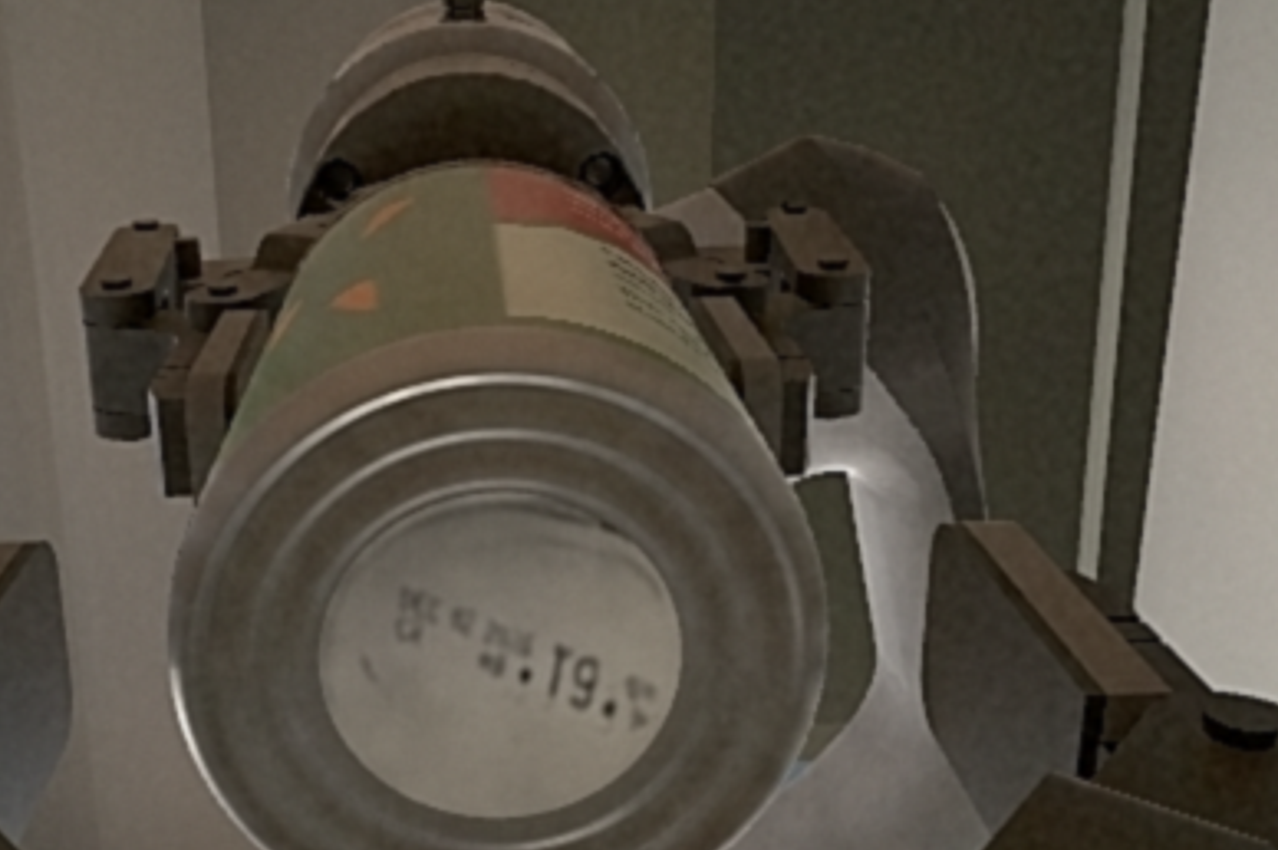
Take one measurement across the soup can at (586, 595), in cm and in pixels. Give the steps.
True span ≈ 6.2 cm
Edge pixels: (224, 445), (820, 693)
Span in the image = √((820 - 224)² + (693 - 445)²) = 646 px
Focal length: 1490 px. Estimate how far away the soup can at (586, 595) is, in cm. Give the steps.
Distance = focal length × true span / span in the image = 1490 × 6.2 / 646 = 14.3 cm
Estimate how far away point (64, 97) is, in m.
1.944
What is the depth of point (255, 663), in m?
0.142
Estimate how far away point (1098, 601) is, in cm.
13.3
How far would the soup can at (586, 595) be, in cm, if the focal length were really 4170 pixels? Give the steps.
Distance = focal length × true span / span in the image = 4170 × 6.2 / 646 = 40.0 cm
